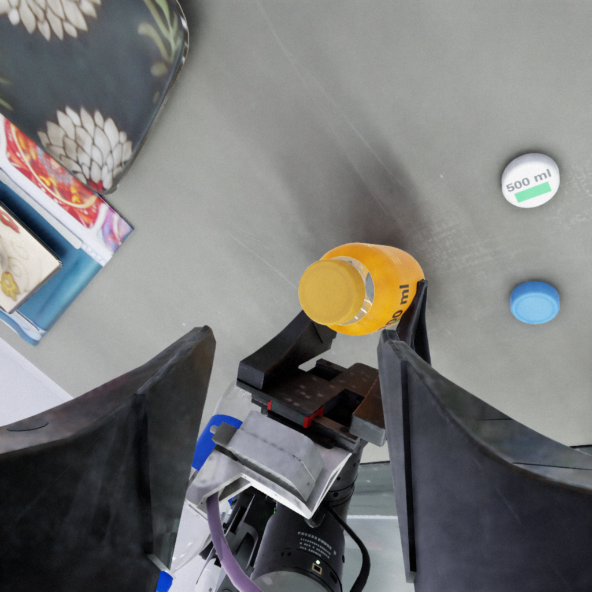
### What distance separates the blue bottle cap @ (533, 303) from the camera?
About 32.6 centimeters

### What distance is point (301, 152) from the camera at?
About 33.1 centimeters

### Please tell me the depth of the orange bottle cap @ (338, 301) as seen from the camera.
About 25.4 centimeters

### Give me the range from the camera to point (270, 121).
About 32.4 centimeters

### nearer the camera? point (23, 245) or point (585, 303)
Point (585, 303)

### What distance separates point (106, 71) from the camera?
About 33.9 centimeters

